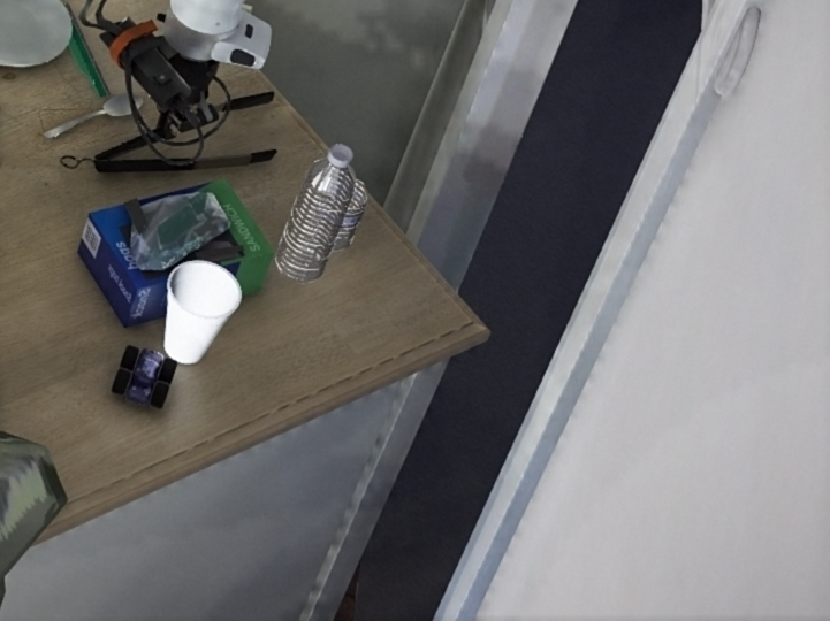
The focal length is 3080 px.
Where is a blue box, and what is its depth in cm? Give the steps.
Location: (204, 215)
Endpoints: (90, 274), (259, 227)
Span in pixels = sqrt((259 - 90)**2 + (274 - 227)**2) = 175 px
True span ~ 21.1 cm
Distance from the camera = focal length * true span / span in pixels = 3080 * 21.1 / 175 = 371.4 cm
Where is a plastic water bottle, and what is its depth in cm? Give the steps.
Location: (310, 234)
Endpoints: (291, 212), (339, 230)
Span in pixels = sqrt((339 - 291)**2 + (230 - 212)**2) = 51 px
True span ~ 6.2 cm
Distance from the camera = focal length * true span / span in pixels = 3080 * 6.2 / 51 = 374.4 cm
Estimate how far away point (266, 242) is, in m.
3.717
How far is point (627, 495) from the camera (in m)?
2.587
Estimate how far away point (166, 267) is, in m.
3.637
